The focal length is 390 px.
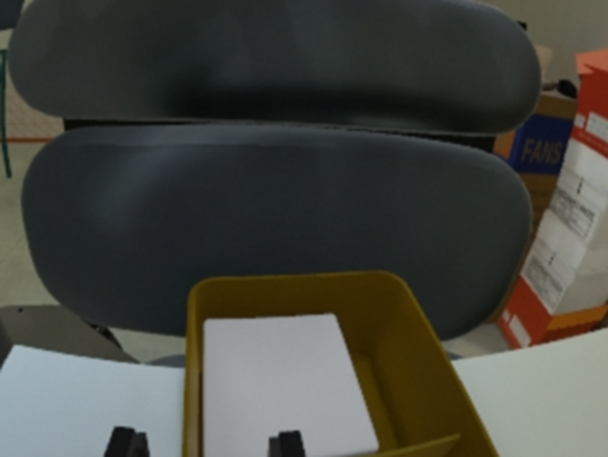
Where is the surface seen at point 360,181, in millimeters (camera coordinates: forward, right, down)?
(491, 72, -58)

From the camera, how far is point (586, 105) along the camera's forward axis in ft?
3.003

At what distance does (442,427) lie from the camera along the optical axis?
0.192 metres

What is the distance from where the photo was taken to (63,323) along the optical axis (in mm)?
750

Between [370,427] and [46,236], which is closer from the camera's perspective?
[370,427]

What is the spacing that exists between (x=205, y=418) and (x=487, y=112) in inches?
19.34

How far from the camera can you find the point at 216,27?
416 millimetres

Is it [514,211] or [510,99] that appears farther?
[514,211]

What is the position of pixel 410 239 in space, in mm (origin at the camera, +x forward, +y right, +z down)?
(534, 147, 17)

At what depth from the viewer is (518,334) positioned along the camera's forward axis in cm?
125.3

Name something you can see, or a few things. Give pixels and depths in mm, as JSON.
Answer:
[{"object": "grey padded chair", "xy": [184, 129], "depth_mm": 479}]

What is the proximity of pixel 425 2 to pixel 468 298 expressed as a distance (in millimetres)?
447

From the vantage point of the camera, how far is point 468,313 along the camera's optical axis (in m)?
0.620

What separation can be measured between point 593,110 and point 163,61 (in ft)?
3.687

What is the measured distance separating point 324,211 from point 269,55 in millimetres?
205

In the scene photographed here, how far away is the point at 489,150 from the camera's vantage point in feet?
1.903

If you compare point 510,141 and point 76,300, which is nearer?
point 76,300

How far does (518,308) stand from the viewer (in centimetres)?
127.1
